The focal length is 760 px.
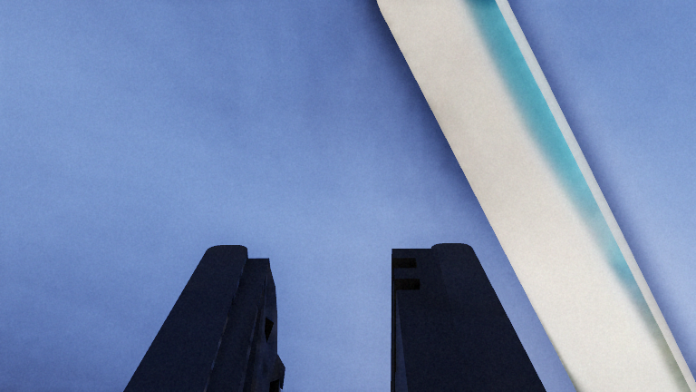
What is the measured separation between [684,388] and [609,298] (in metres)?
0.014

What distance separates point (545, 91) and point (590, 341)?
0.097 ft

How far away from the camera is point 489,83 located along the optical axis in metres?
0.074

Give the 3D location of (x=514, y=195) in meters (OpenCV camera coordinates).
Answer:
(0.017, 0.000, 0.079)

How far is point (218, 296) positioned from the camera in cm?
6.1

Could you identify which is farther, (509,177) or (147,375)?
(509,177)

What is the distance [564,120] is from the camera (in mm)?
75

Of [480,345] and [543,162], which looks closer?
[480,345]

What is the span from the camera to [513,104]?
2.94 inches

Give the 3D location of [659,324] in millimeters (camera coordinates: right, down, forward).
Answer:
(33, 14, 81)

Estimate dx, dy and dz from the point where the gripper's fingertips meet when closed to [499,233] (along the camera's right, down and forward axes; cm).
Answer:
(1.7, -0.8, 1.0)

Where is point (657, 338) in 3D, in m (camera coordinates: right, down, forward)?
(0.033, 0.015, 0.081)

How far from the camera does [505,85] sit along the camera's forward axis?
0.074 m

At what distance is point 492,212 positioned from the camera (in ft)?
0.267

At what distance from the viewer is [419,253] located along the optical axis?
0.068 m

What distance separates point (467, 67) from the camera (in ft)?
0.244

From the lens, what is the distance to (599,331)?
84 millimetres

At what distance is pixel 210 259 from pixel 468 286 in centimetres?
2.3

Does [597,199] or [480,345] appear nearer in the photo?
[480,345]

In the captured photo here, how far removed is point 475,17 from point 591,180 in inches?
0.79

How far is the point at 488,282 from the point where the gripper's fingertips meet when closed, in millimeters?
16
